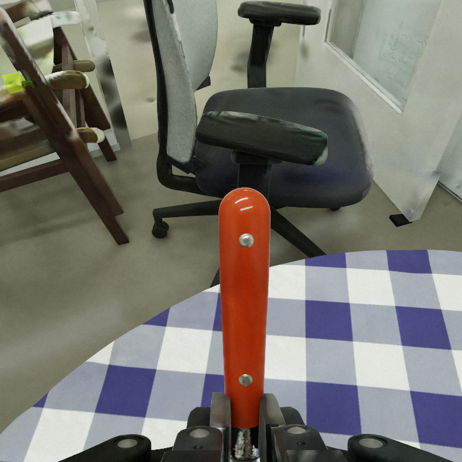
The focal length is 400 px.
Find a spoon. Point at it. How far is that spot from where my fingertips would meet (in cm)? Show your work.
Where the fingertips would meet: at (243, 418), depth ≈ 15.1 cm
Spoon: at (248, 327), depth ≈ 13.6 cm
Ahead = object depth - fingertip depth = 13.6 - 15.1 = -1.5 cm
Right of the fingertips ≈ 0.1 cm
Down from the fingertips ≈ -3.8 cm
Distance = √(ahead² + right² + down²) = √((-1.5)² + 0.1² + (-3.8)²) = 4.1 cm
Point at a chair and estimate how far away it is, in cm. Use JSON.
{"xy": [38, 42], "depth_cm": 122.5}
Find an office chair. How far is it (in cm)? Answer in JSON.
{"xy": [242, 126], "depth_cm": 70.6}
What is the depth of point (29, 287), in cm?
131.1
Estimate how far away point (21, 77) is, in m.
0.922
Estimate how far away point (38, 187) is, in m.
1.640
